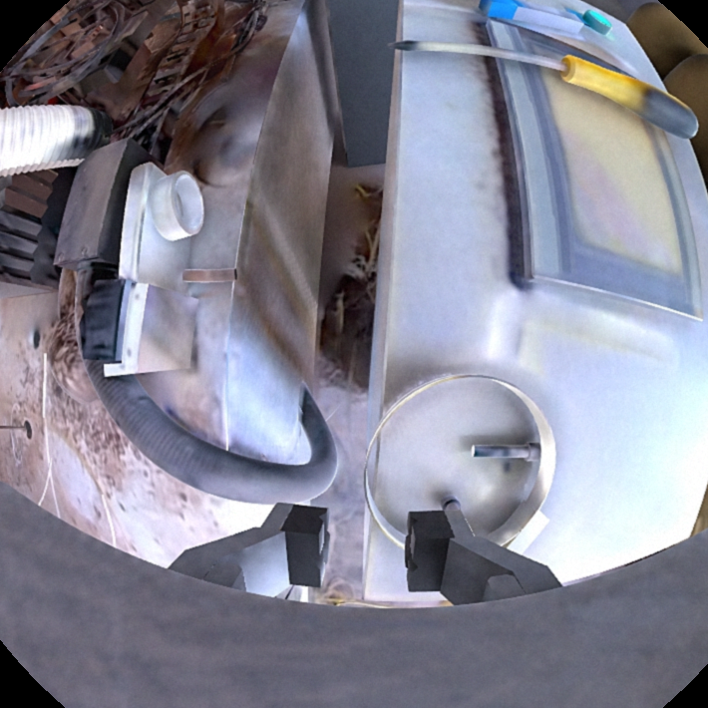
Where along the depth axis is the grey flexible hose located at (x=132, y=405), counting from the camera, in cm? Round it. 26 centimeters.
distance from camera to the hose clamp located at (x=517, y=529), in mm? The depth is 110 millimeters.
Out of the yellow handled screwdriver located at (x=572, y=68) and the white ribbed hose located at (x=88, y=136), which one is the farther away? The white ribbed hose sits farther back.
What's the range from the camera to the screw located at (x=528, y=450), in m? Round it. I'd estimate 0.11 meters.
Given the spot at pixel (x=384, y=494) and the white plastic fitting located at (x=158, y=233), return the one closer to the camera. The spot at pixel (x=384, y=494) is nearer the lens.
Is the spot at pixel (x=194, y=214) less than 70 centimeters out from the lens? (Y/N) Y.
